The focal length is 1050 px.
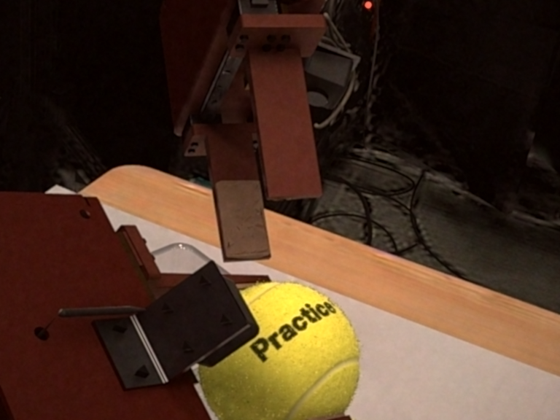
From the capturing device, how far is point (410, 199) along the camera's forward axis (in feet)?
7.65

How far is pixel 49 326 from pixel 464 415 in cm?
36.9

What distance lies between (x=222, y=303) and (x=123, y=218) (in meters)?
0.45

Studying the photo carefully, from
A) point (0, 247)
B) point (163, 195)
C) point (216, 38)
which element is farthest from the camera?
point (163, 195)

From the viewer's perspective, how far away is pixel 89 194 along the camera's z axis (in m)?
0.85

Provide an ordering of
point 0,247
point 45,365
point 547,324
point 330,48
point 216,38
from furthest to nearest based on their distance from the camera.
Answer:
point 547,324 → point 330,48 → point 216,38 → point 0,247 → point 45,365

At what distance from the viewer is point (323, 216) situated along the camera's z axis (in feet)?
7.30

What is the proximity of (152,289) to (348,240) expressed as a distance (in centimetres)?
45.0

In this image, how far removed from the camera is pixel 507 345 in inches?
29.32

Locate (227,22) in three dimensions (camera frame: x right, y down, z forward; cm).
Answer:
(-2.3, -8.1, 45.6)

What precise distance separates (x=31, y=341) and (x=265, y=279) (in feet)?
0.45

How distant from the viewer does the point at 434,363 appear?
68.4 cm

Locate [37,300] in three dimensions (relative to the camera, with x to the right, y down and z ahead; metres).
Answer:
(-0.079, 0.029, 0.343)

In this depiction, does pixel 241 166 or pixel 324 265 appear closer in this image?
pixel 241 166

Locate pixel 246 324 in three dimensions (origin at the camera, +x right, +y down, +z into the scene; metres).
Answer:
(-0.011, 0.037, 0.345)

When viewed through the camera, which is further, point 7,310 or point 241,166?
point 241,166

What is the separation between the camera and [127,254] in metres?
0.39

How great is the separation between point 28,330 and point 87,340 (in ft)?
0.07

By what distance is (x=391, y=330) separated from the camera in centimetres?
70.8

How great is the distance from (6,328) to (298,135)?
0.541 feet

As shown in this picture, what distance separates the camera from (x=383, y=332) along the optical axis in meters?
0.70

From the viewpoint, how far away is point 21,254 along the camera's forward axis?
1.157 feet

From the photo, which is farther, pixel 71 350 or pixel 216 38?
pixel 216 38
